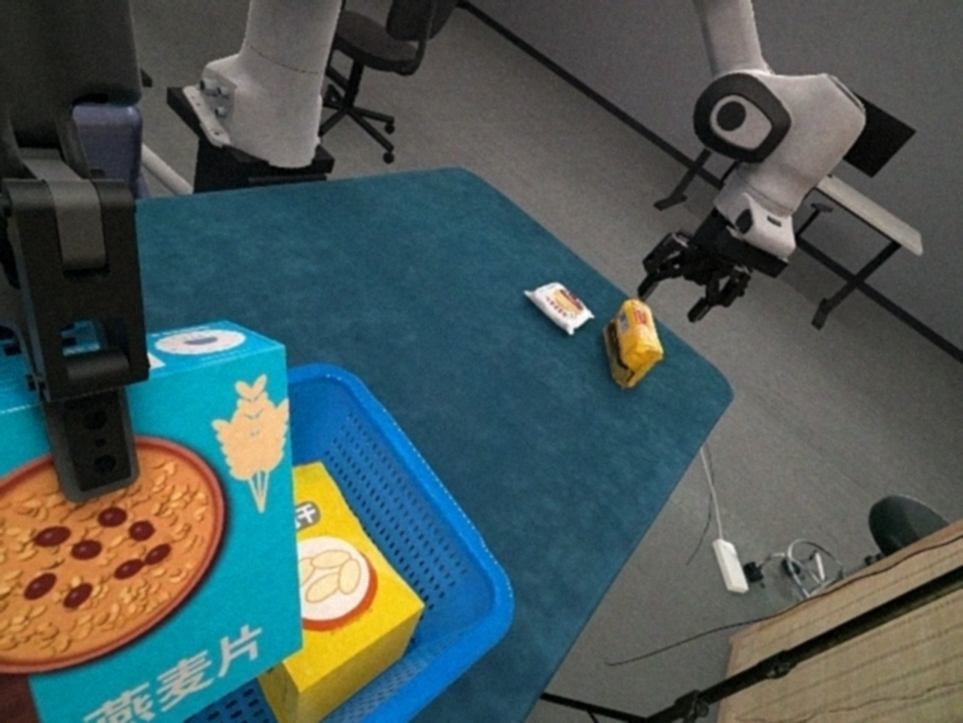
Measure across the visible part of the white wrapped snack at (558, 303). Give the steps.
Actual size ≈ 8.9 cm
Opposite edges: (541, 286), (580, 325)
Size in pixels = √((580 - 541)² + (325 - 286)²) = 55 px
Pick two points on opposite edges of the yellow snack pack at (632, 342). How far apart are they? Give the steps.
Actual size ≈ 8.0 cm
Opposite edges: (608, 350), (655, 335)
Size in pixels = √((655 - 608)² + (350 - 335)²) = 49 px
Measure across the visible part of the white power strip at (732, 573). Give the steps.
Actual size ≈ 16.5 cm
Opposite edges: (722, 541), (738, 591)
Size in pixels = √((738 - 722)² + (591 - 541)²) = 52 px
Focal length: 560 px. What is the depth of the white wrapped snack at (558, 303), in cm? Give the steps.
Depth = focal length × actual size / size in pixels = 560 × 8.9 / 55 = 90.6 cm
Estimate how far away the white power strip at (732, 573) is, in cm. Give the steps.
Depth = focal length × actual size / size in pixels = 560 × 16.5 / 52 = 177.7 cm
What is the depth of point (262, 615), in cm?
26.0
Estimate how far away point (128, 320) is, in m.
0.15
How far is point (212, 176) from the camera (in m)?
0.88
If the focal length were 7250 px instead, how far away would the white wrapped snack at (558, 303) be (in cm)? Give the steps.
Depth = focal length × actual size / size in pixels = 7250 × 8.9 / 55 = 1173.2 cm
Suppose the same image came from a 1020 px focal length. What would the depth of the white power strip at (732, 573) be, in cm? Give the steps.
Depth = focal length × actual size / size in pixels = 1020 × 16.5 / 52 = 323.7 cm
